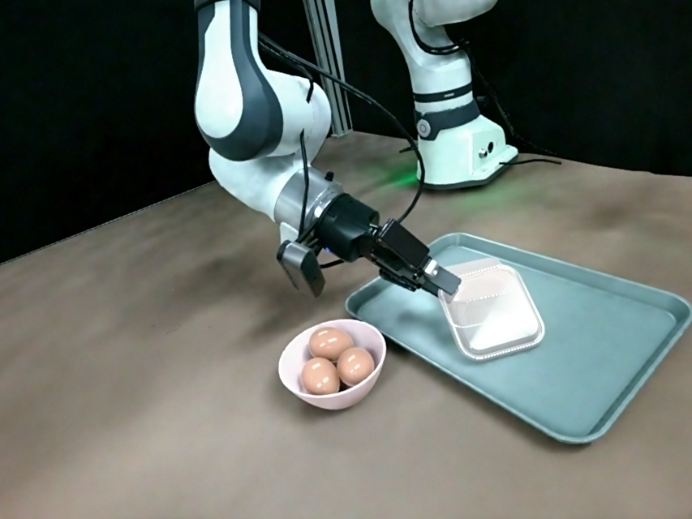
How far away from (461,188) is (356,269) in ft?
1.099

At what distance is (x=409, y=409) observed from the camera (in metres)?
0.452

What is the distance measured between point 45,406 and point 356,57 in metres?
1.180

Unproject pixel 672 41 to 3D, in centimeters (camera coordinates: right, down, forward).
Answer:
(51.2, -34.1, 67.7)

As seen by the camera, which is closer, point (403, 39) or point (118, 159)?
point (403, 39)

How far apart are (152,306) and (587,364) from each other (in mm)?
658

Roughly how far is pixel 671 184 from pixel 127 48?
1.237 metres

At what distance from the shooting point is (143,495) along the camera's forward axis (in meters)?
0.433

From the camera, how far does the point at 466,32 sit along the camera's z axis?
0.993 m

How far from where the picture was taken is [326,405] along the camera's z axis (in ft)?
1.478

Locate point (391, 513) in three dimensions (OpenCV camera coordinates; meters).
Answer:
(0.038, 0.212, 0.365)

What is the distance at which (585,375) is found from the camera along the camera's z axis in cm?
43.7

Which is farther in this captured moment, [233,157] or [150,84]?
[150,84]

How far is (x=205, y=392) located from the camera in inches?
21.33

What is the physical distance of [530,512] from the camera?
0.342 m

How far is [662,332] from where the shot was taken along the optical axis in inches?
18.17
